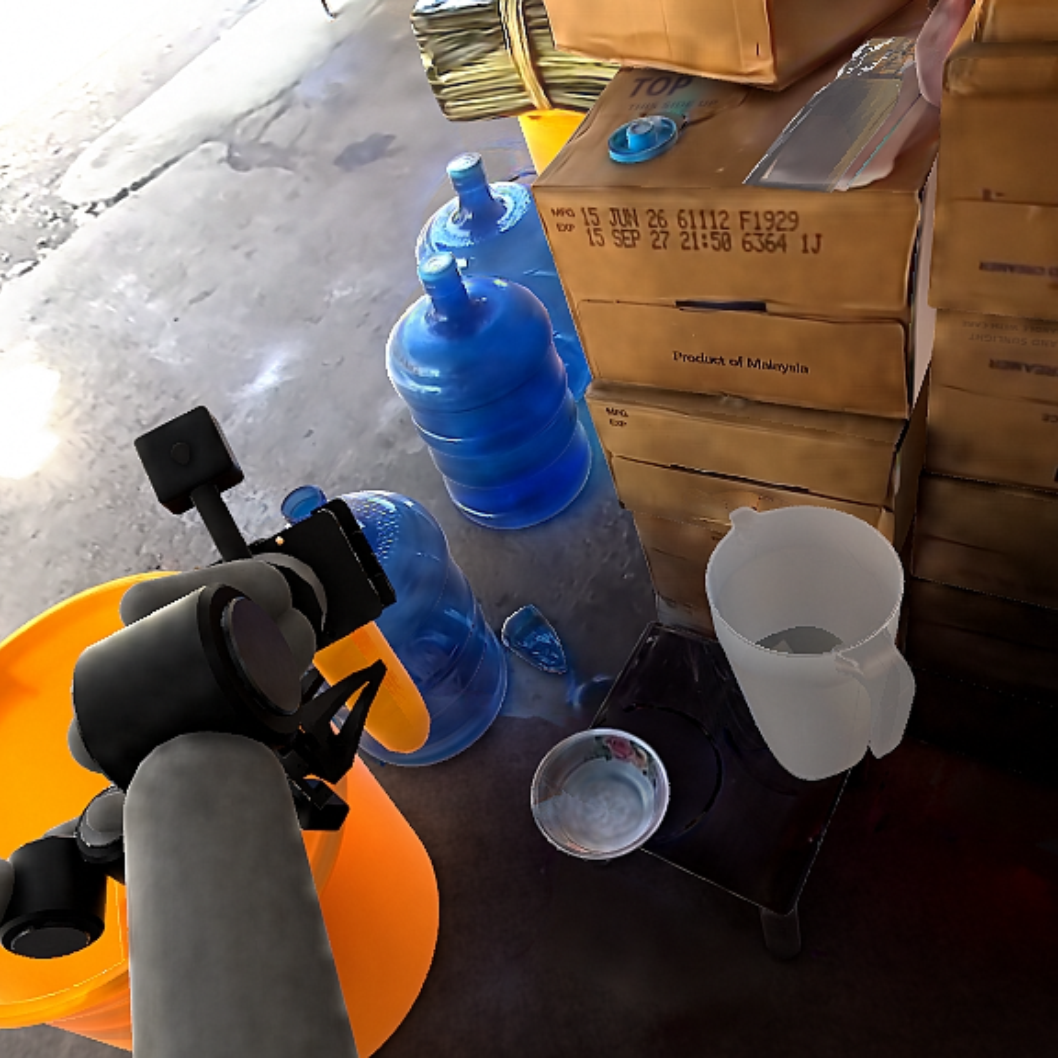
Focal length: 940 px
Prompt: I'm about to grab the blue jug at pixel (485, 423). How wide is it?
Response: 0.8 feet

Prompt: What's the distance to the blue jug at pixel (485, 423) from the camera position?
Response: 4.6 feet

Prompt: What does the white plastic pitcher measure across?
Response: 0.5 feet

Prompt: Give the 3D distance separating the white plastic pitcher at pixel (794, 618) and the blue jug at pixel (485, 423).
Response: 1.9 feet

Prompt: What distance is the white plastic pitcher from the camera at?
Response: 3.3 feet

